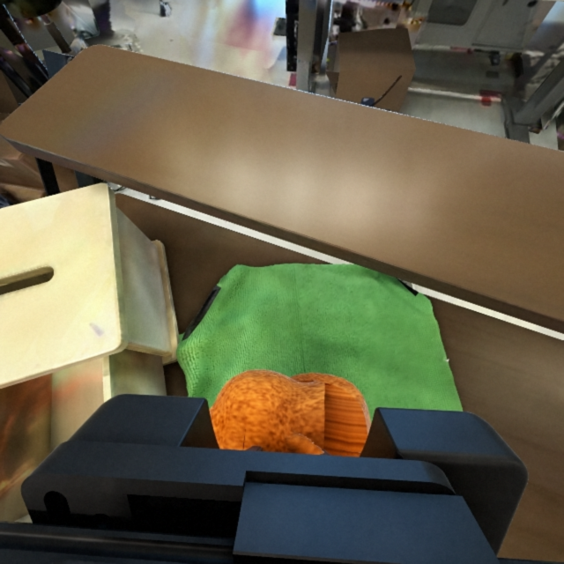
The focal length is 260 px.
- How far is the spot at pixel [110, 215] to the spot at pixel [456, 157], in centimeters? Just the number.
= 28.4
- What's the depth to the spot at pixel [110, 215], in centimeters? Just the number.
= 21.5
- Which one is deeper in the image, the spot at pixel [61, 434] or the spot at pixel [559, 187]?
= spot at pixel [61, 434]
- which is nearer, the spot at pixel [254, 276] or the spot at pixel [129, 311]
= spot at pixel [129, 311]
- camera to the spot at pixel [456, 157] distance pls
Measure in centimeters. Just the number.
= 20.6
